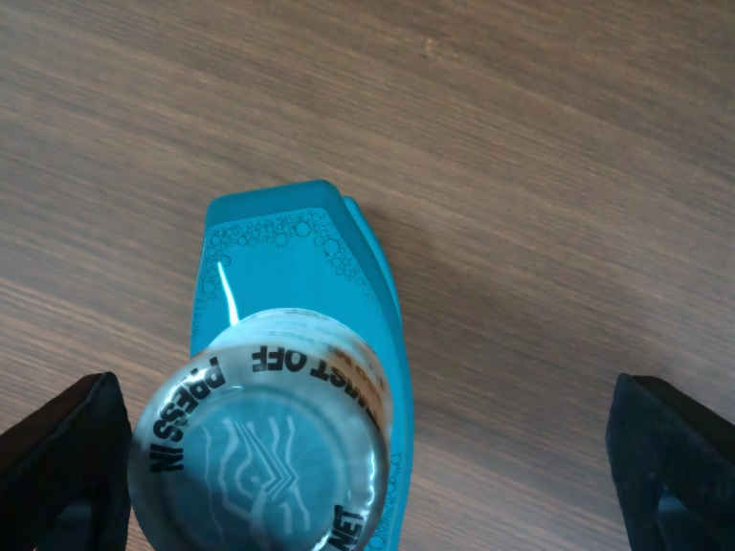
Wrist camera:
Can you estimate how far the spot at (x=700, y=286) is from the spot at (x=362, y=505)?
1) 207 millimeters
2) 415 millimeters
1) 207 millimeters
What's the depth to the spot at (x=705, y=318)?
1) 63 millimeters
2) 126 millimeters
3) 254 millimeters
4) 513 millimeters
3) 254 millimeters
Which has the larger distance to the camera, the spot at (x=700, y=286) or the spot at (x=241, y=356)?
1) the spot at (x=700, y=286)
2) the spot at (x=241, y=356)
1) the spot at (x=700, y=286)
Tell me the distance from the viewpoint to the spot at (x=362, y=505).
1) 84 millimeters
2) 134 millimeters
1) 84 millimeters
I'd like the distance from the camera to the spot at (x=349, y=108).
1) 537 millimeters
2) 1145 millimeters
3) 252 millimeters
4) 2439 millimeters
3) 252 millimeters
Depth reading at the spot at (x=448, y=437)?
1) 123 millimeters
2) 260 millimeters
2) 260 millimeters
